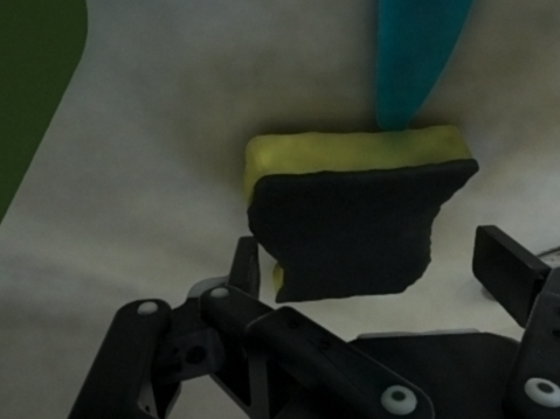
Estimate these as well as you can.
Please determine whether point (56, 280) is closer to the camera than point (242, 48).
No

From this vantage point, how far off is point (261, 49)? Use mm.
103 millimeters

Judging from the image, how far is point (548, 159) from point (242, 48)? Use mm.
127 millimeters

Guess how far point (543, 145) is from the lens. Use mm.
144 millimeters

